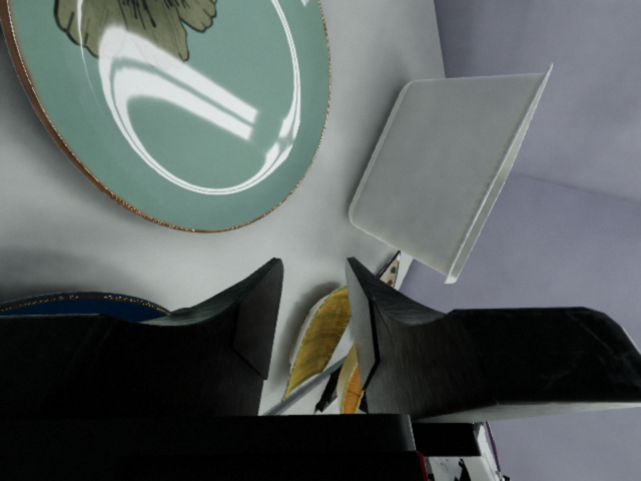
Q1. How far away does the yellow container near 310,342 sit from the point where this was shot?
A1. 18.4 inches

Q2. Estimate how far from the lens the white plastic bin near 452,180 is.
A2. 12.2 inches

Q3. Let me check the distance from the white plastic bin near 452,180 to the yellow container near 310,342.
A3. 13.8 inches

